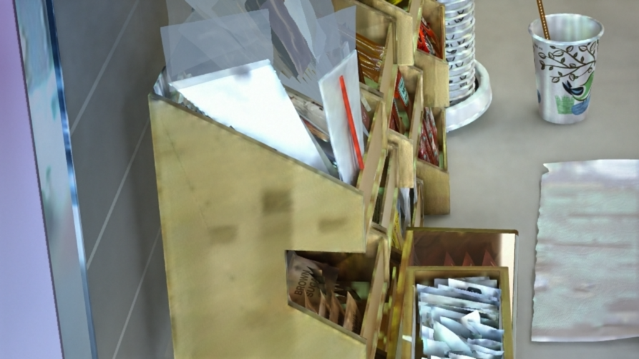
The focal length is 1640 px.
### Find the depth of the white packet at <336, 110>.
I'd say 1.20 meters.

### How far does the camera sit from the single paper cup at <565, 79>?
Depth: 1.95 meters.

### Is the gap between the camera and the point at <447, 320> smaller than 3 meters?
Yep.

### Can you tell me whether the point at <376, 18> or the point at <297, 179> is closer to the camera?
The point at <297, 179> sits closer.

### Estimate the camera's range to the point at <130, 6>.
Roughly 1.26 meters from the viewpoint.

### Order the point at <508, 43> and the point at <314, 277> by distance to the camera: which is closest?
The point at <314, 277> sits closer.

